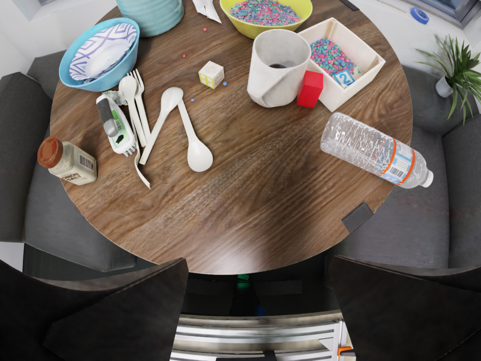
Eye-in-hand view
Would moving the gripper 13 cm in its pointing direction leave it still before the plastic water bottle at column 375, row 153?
yes
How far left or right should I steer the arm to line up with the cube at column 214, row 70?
5.2 cm to the left
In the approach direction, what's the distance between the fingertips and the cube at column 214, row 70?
32.7 cm
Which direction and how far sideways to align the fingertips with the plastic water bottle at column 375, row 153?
17.7 cm to the right
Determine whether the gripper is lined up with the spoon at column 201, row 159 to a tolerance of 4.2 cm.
no
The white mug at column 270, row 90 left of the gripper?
no
